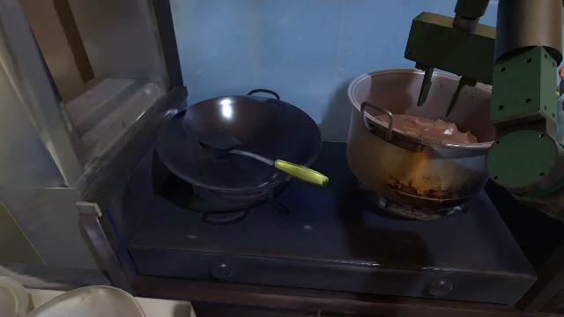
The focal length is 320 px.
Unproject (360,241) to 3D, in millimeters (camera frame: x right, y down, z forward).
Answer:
(144, 152, 583)

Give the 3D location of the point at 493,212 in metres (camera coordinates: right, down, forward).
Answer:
(0.431, 0.111, 0.650)

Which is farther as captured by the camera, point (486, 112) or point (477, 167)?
point (486, 112)

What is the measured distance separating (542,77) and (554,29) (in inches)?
2.43

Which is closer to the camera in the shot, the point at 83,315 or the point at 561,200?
the point at 561,200

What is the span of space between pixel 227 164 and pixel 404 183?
1.205 ft

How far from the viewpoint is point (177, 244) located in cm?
56.7

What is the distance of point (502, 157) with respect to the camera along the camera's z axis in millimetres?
321

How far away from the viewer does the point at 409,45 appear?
0.568 metres

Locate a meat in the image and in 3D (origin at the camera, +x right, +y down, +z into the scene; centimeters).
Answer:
(464, 139), at (38.0, -3.9, 66.1)

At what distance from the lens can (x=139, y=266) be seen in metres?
0.597

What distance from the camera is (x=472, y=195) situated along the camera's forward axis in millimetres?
561

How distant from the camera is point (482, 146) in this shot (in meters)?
0.462

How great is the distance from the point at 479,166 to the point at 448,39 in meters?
0.213

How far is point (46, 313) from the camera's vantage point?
39.0cm

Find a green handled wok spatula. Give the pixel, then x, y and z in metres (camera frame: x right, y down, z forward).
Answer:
[291,170], at (0.016, 0.020, 0.535)

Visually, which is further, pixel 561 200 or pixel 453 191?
pixel 453 191

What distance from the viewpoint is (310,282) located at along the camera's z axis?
588 mm

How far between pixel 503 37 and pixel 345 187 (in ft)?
1.355
